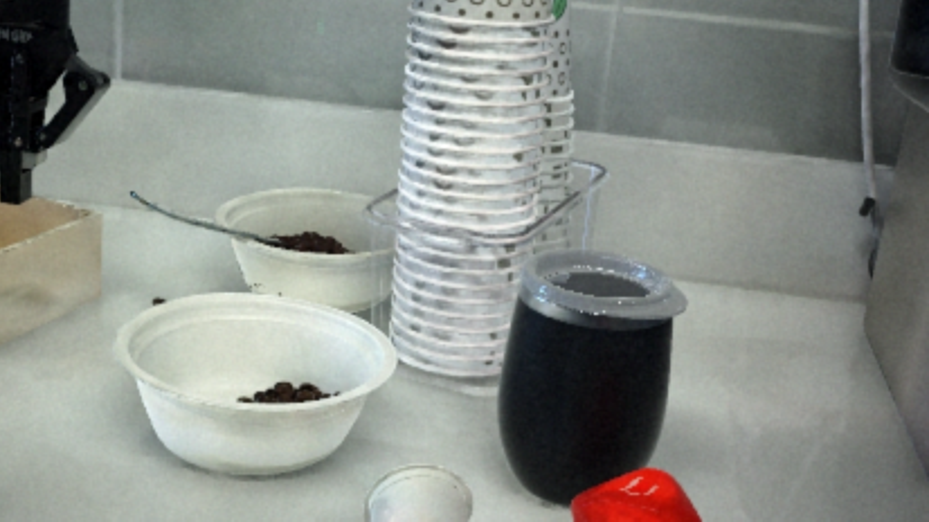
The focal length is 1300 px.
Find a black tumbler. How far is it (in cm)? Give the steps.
Location: (552, 376)
Edge pixels: (499, 384), (663, 422)
Size in pixels = √((663 − 499)² + (422 − 384)²) = 168 px
Real size ≈ 8.5 cm
Depth = focal length × real size / size in pixels = 1300 × 8.5 / 168 = 65.8 cm
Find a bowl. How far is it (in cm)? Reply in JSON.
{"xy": [183, 376], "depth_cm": 76.0}
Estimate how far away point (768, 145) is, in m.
1.001
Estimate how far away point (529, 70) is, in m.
0.765
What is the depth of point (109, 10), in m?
1.083
